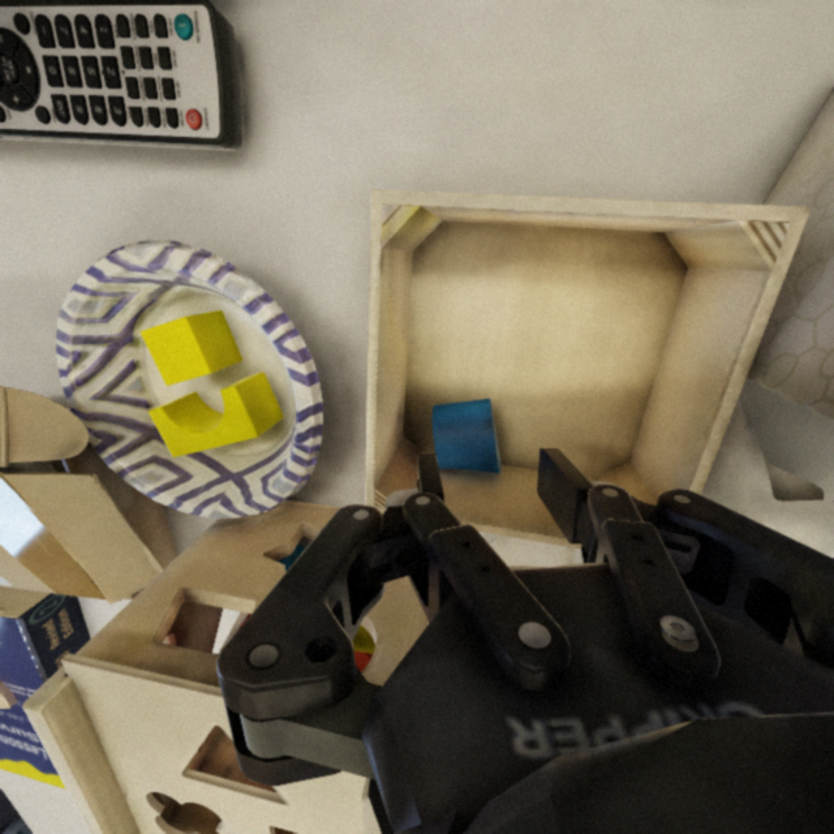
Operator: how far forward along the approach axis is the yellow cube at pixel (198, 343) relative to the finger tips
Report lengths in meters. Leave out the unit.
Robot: 0.057
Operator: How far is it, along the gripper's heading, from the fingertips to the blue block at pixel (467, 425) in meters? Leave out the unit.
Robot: 0.041
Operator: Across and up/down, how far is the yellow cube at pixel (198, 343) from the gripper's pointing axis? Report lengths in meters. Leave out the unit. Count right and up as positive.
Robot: (-0.137, +0.045)
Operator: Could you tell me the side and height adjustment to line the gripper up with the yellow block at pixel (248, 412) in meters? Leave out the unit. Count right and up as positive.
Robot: (-0.115, +0.009)
